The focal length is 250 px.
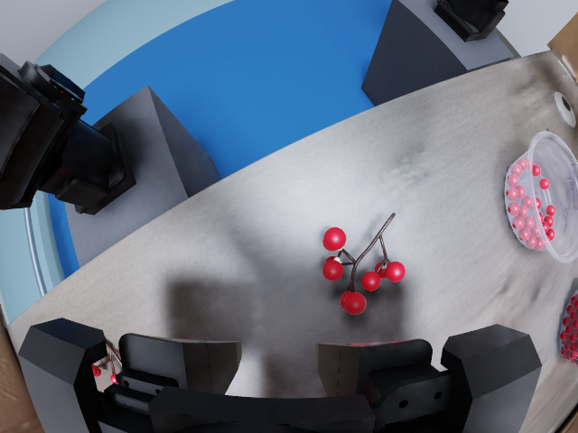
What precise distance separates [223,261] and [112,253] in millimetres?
105

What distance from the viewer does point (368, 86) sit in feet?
1.380

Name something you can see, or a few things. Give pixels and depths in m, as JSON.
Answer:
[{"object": "brown stem berry spray", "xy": [348, 302], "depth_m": 0.141}]

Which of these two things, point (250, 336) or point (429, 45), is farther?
point (429, 45)

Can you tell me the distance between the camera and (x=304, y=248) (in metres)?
0.179

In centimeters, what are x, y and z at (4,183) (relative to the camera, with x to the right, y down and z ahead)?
(-15.0, -1.7, 7.2)

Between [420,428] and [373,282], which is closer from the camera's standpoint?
[420,428]

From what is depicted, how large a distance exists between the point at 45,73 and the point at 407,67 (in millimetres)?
398

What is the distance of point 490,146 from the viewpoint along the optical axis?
0.187 metres

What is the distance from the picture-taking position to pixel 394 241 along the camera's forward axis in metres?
0.178

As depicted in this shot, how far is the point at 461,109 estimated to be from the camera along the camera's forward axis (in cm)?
19.3

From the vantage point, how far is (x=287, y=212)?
0.183m

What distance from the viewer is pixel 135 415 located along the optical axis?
0.055 metres

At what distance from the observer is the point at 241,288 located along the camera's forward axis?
0.576 ft

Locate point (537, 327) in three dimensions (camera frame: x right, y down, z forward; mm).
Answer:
(266, 118, 159)

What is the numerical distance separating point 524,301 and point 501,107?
0.680 ft

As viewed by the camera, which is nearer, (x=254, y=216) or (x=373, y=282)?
(x=373, y=282)

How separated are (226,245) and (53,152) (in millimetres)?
145
